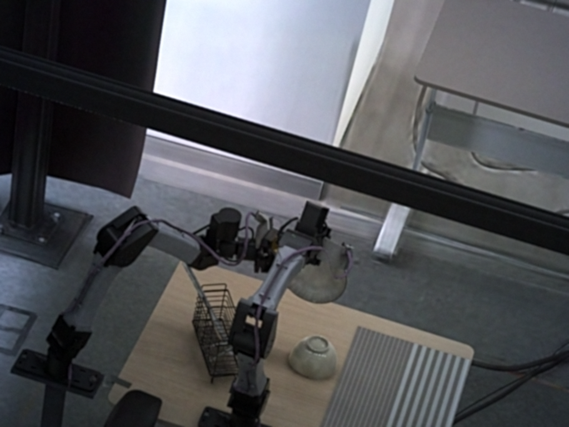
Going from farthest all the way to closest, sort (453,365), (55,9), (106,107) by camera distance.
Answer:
(55,9), (453,365), (106,107)

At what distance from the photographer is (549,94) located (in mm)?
5518

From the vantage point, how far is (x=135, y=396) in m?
4.40

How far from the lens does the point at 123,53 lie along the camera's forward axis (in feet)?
17.93

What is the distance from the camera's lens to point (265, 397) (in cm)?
433.2

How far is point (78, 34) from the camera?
5.46 metres

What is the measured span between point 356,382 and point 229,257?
45.0 cm

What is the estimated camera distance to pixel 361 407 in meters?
4.54

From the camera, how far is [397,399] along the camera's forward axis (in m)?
4.59

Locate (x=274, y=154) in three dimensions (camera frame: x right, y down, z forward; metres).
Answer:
(-0.015, -0.085, 2.683)

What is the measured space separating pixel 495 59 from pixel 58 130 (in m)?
1.34

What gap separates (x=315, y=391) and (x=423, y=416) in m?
0.27

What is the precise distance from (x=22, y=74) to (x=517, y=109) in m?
2.91

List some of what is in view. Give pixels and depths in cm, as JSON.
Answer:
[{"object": "black wire basket", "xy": [209, 348], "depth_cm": 451.1}, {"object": "round ceramic container", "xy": [318, 353], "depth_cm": 458.6}]

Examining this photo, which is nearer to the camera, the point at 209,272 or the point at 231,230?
the point at 231,230

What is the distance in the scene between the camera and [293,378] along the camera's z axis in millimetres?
4589

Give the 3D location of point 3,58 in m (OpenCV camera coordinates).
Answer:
(-0.411, -0.226, 2.729)

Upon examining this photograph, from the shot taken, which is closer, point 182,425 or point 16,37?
point 182,425
